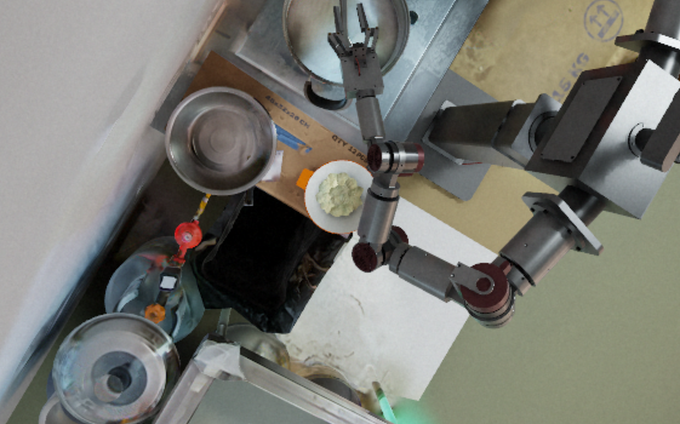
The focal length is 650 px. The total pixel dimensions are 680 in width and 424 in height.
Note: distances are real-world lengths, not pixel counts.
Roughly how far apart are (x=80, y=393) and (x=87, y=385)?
0.029m

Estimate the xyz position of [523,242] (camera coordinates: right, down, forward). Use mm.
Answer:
(372, 63, 1298)

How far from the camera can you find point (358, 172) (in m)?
1.771

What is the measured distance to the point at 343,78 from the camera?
1.372m

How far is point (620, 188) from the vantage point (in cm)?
123.9

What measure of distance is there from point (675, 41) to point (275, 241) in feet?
5.547

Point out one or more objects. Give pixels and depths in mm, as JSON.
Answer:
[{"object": "orange white bowl", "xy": [310, 190], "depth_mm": 1762}, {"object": "large steel lid", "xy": [143, 344], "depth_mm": 1850}, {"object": "empty steel bowl", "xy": [241, 129], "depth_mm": 1746}]

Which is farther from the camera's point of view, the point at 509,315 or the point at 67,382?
the point at 67,382

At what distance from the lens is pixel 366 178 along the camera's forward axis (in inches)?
69.56

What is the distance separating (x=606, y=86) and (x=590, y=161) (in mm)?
199

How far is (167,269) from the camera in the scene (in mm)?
1926

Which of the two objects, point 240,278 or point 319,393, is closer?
point 319,393

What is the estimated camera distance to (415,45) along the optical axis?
1.763 meters

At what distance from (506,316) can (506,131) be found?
25.96 inches

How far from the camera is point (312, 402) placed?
6.163ft

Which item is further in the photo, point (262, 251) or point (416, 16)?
point (262, 251)

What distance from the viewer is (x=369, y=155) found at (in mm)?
1354

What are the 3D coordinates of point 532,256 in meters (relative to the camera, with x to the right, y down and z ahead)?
(0.388, 0.089, 1.282)
